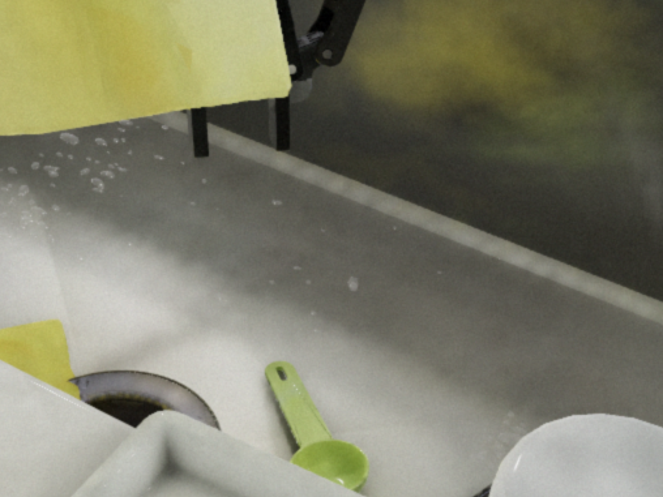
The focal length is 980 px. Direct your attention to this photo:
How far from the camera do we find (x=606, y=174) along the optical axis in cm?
60.8

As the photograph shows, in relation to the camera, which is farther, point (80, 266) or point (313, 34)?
point (80, 266)

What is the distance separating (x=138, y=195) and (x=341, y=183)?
0.14 m

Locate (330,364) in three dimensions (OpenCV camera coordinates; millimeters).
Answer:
(0, 71, 602)

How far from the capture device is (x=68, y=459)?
0.25 meters

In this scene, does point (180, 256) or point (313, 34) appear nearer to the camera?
point (313, 34)

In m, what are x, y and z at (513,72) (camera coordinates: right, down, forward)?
(0.114, -0.111, 0.607)

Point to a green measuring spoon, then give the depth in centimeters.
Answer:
(345,457), 53.9 centimeters

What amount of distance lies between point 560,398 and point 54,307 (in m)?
0.32

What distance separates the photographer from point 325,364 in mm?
602

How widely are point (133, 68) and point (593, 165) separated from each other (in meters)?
0.41

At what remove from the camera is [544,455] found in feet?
0.28

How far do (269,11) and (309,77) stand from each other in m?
0.24

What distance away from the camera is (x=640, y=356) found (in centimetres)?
60.9

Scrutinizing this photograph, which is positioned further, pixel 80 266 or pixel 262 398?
pixel 80 266

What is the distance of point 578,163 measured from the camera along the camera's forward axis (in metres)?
0.61

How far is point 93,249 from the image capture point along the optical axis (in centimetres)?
67.5

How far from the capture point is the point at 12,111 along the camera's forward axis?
0.26m
